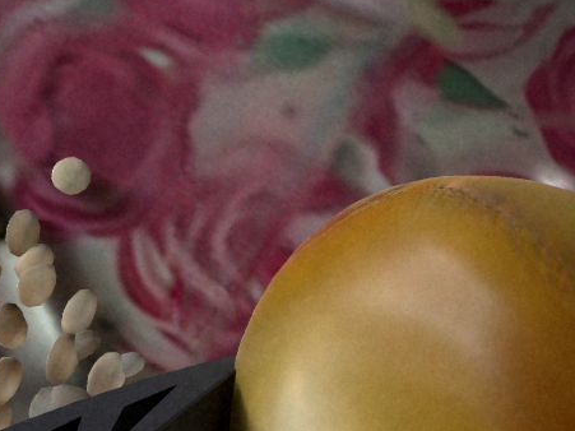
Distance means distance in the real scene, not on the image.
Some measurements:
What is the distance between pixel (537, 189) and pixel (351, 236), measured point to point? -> It comes to 21 mm.
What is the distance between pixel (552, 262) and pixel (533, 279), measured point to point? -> It comes to 3 mm.
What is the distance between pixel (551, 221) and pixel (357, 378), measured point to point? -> It comes to 25 mm.
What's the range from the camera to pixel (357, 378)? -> Maybe 86 mm.
